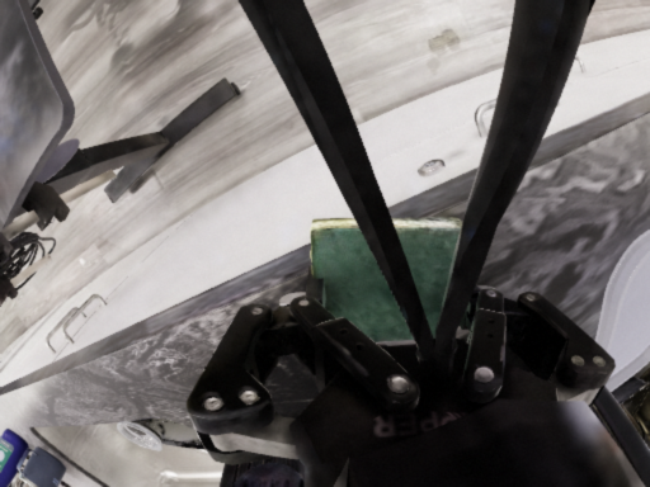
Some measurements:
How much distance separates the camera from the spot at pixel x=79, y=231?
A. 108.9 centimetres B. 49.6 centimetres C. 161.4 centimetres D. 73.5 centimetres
A.
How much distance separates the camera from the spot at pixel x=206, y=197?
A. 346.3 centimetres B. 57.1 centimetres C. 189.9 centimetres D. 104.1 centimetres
D.
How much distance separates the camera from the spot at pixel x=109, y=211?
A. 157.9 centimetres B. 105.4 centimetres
B.
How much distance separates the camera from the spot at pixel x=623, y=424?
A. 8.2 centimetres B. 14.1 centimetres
A.
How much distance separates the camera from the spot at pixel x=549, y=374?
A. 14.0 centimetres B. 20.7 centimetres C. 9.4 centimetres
C.
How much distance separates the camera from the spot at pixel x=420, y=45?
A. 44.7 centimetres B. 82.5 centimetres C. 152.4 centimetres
B.
